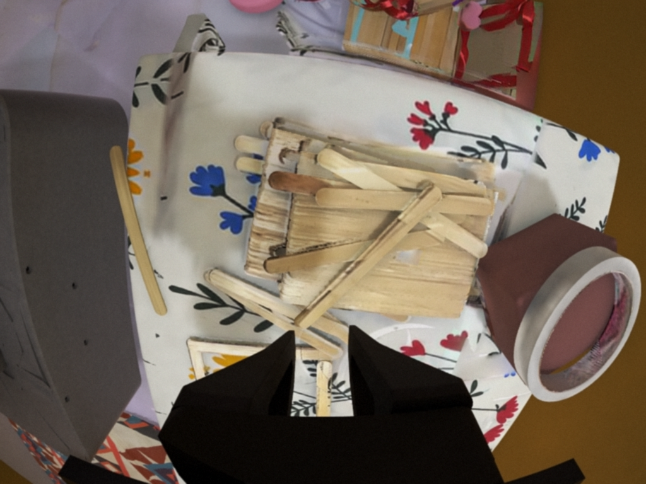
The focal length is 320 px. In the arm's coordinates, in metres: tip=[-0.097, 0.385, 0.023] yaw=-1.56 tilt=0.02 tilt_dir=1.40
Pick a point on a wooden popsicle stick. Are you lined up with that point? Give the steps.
Wooden popsicle stick: pixel (142, 256)
Spot straight below the gripper: (323, 291)
Offset right in the picture ≈ -0.139 m
Offset up in the picture ≈ 0.010 m
Picture right, in the arm's axes = (cos(yaw), sin(yaw)) = (cos(-1.56), sin(-1.56)) = (0.011, -1.000)
Picture up, in the arm's axes = (-sin(yaw), cos(yaw)) = (1.000, 0.011)
Move = offset right × picture right + offset up × picture up = -0.139 × (0.011, -1.000) + 0.010 × (1.000, 0.011) = (0.008, 0.139) m
Target = tip + move = (-0.097, 0.385) + (0.008, 0.139) = (-0.089, 0.524) m
Distance to move = √(0.008² + 0.139²) = 0.139 m
Lined up (within 0.02 m)? 0.139 ≥ 0.02, so no
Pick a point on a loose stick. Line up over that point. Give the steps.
Loose stick: pixel (337, 164)
Spot straight below the gripper: (323, 291)
Offset right in the picture ≈ 0.007 m
Offset up in the picture ≈ 0.074 m
Picture right, in the arm's axes = (cos(yaw), sin(yaw)) = (cos(-1.56), sin(-1.56)) = (0.011, -1.000)
Picture up, in the arm's axes = (-sin(yaw), cos(yaw)) = (1.000, 0.011)
Move = offset right × picture right + offset up × picture up = 0.007 × (0.011, -1.000) + 0.074 × (1.000, 0.011) = (0.074, -0.006) m
Target = tip + move = (-0.097, 0.385) + (0.074, -0.006) = (-0.023, 0.379) m
Distance to move = √(0.074² + (-0.006)²) = 0.074 m
Lined up before moving (within 0.02 m)? 0.074 ≥ 0.02, so no
